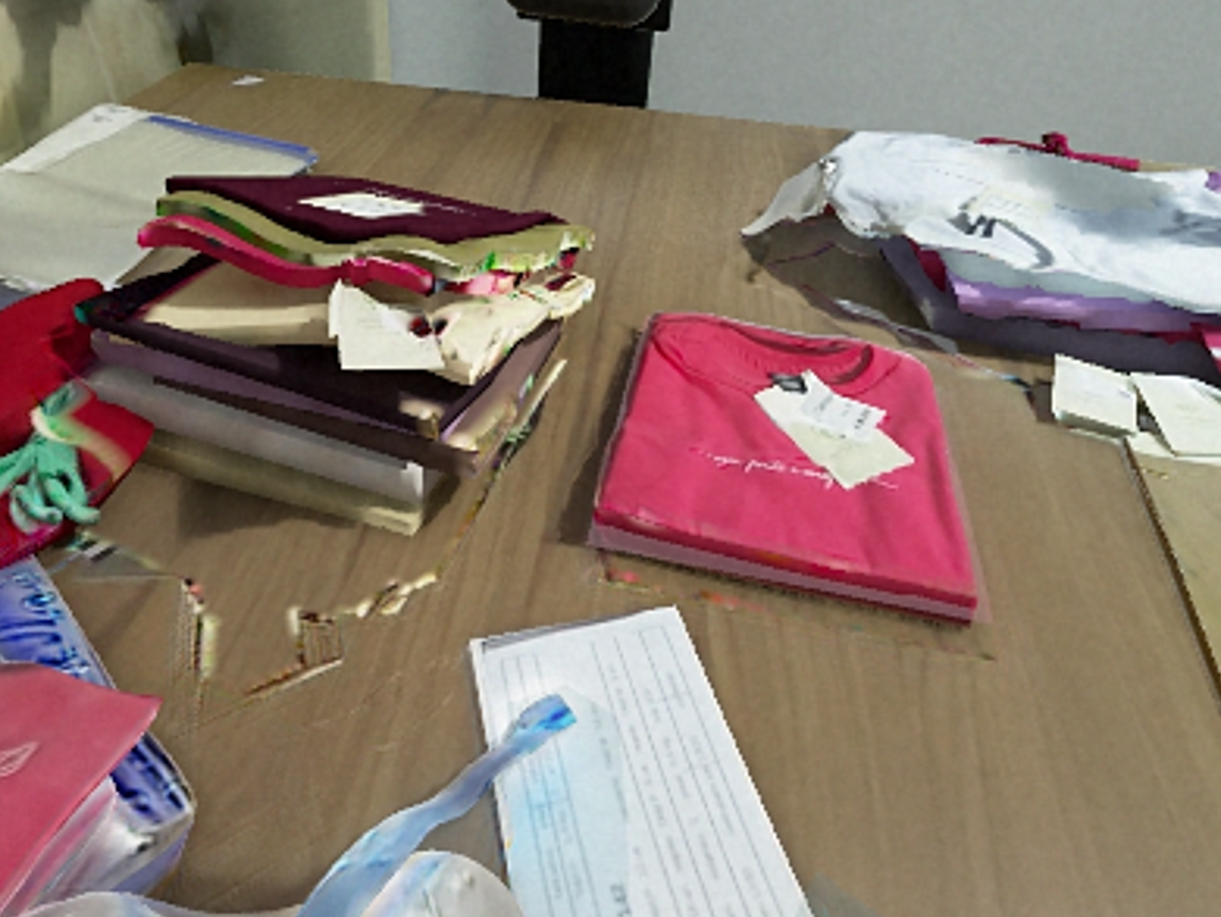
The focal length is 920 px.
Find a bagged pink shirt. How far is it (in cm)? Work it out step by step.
Location: (878, 511)
Opposite edges: (617, 421), (964, 494)
Size in the image = √((964 − 617)² + (494 − 421)²) = 355 px
Real size ≈ 19.7 cm
Depth = focal length × real size / size in the image = 920 × 19.7 / 355 = 51.1 cm
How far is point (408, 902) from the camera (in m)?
0.275
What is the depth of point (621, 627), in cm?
44.9
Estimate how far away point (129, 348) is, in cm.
52.5
